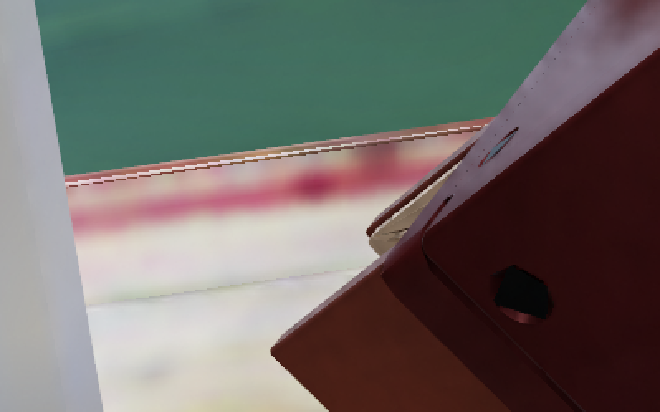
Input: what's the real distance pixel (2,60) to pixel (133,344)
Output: 27.4 centimetres.
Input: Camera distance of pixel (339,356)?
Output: 31.8 centimetres.
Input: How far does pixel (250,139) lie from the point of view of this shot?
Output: 44.5 centimetres.
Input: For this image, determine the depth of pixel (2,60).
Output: 13.0 centimetres.
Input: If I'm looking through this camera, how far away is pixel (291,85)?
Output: 45.6 centimetres.
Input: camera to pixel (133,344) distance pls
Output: 40.2 centimetres.
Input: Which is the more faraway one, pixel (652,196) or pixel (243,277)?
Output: Pixel (243,277).
